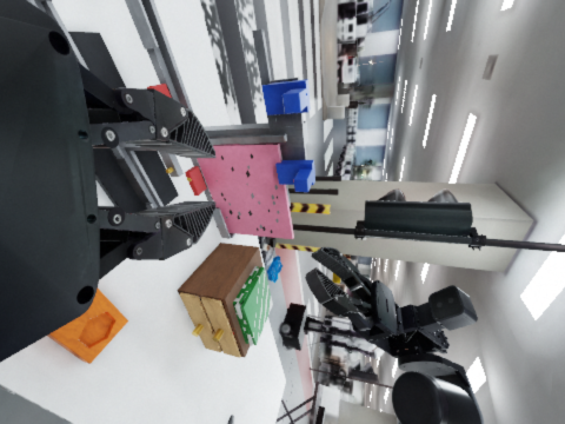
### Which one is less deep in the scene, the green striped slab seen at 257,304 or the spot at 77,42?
The spot at 77,42.

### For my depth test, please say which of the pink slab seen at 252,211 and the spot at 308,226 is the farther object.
The spot at 308,226 lies farther out.

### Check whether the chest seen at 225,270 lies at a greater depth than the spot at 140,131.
Yes.

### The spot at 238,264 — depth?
It's roughly 55.7 centimetres from the lens.

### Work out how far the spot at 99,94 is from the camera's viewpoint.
9.1 centimetres from the camera.

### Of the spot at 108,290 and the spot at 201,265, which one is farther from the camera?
The spot at 201,265 is more distant.

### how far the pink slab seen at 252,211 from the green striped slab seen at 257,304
Straight line: 31.4 centimetres.

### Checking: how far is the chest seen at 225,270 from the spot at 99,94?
~49.4 centimetres

